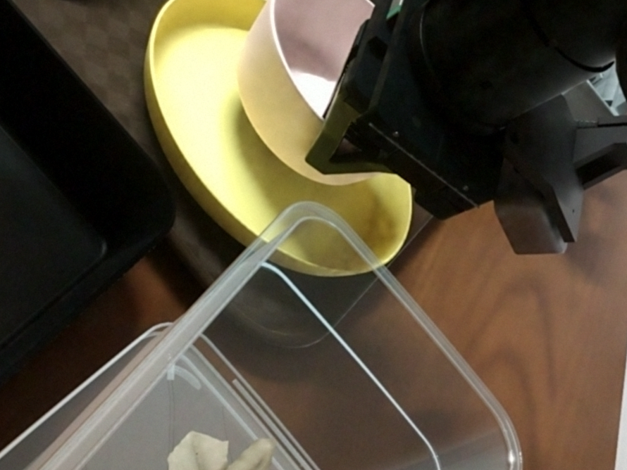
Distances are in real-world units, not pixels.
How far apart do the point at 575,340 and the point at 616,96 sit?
265 mm

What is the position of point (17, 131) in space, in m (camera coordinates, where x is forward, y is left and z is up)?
(0.361, 0.126, 0.044)

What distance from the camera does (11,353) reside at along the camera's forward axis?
0.946 ft

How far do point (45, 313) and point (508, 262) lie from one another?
382mm

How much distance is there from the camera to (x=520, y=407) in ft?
1.764

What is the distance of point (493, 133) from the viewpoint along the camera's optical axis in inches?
13.84

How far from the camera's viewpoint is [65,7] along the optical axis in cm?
42.2

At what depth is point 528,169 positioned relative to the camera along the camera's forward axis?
350mm

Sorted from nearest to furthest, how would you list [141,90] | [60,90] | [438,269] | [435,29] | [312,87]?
[435,29] → [60,90] → [141,90] → [312,87] → [438,269]

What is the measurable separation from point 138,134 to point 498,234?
1.031 feet

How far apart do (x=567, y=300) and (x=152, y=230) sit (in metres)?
0.408

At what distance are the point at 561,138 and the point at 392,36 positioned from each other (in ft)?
0.299

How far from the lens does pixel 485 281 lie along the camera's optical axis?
58.3 centimetres

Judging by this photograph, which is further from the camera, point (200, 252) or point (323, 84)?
point (323, 84)

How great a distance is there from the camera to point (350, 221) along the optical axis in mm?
494

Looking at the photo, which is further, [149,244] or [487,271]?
[487,271]

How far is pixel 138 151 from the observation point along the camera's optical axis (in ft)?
1.143

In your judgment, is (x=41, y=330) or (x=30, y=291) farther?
(x=30, y=291)

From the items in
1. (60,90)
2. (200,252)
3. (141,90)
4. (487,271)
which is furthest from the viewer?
(487,271)

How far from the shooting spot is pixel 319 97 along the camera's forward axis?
492 mm

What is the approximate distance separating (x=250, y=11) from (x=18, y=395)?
0.286 meters

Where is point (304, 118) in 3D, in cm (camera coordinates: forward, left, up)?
(40.8, 0.4, 5.6)

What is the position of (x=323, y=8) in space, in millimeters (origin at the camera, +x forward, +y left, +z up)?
(482, -5, 130)
